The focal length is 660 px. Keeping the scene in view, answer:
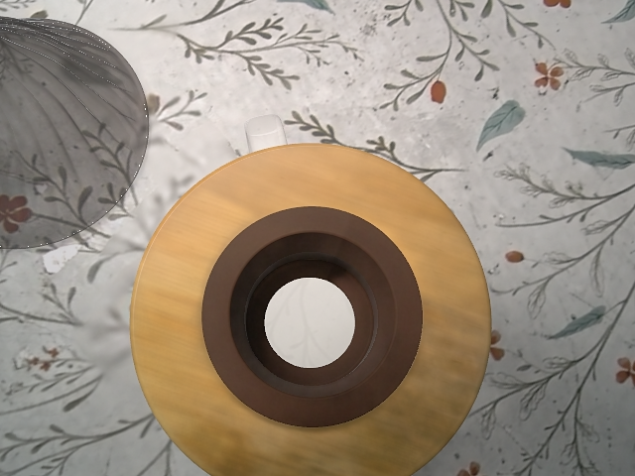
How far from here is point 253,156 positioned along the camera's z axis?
0.635ft

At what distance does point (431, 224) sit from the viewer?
0.627 feet

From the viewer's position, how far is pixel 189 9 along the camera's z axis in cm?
31.7

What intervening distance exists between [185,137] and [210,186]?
0.119m

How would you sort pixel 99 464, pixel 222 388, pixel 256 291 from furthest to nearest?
1. pixel 99 464
2. pixel 256 291
3. pixel 222 388

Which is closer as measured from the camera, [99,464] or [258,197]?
[258,197]

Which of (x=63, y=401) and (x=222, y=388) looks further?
(x=63, y=401)

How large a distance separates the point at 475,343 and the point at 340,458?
0.159 ft

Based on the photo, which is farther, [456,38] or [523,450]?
[456,38]

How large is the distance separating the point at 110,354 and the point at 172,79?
12.8 centimetres

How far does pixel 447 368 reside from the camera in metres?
0.182

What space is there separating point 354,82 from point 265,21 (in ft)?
0.173

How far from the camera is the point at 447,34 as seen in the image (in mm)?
320

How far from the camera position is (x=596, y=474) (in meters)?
0.276

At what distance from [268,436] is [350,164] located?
8.0 centimetres

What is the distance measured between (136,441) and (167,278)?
117 mm

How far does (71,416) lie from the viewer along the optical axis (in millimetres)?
272

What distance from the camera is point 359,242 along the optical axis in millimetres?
189

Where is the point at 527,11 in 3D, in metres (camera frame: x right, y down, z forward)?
(0.103, -0.111, 0.325)

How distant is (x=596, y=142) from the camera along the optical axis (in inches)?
12.22

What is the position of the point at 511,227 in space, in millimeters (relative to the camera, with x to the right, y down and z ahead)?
(88, -5, 299)

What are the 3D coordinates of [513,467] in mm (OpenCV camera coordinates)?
(82, 96, 275)

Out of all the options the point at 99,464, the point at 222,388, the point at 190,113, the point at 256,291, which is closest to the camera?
the point at 222,388
